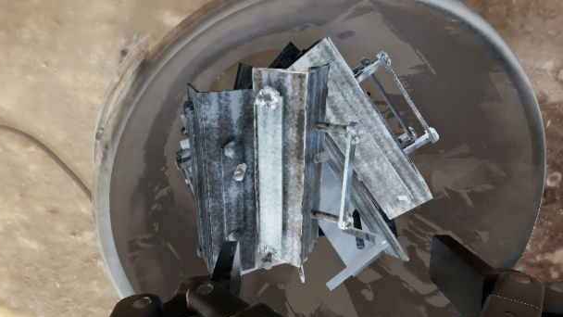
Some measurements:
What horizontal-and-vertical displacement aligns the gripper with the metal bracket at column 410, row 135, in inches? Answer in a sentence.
4.5 inches to the right and 1.3 inches up should do it.
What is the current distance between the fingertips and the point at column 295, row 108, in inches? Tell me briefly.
Approximately 5.0 inches.
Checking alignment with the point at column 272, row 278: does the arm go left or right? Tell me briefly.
Easy: left.
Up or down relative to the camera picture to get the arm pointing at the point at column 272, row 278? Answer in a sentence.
Go down.
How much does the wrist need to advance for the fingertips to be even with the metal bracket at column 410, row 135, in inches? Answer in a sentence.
The metal bracket at column 410, row 135 is 7.5 inches ahead.
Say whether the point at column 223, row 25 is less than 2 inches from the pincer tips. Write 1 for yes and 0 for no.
0
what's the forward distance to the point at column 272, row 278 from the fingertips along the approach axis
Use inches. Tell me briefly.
Close to 8.1 inches.
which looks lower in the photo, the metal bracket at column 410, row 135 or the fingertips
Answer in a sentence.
In the photo, the fingertips appear lower than the metal bracket at column 410, row 135.
